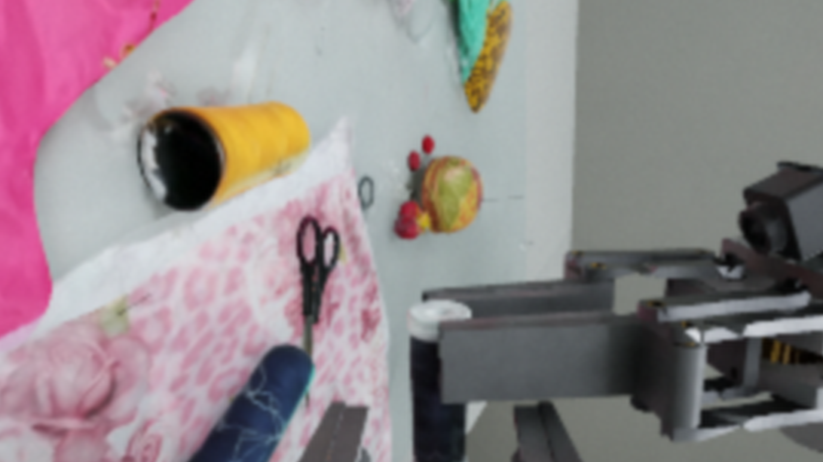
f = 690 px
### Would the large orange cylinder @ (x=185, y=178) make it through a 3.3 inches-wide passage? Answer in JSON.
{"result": true}

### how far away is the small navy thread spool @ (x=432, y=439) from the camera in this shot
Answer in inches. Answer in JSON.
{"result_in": 8.7}

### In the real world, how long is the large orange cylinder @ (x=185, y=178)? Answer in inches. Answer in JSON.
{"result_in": 3.6}

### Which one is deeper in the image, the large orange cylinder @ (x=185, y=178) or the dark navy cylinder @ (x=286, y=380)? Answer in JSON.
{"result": "dark navy cylinder"}

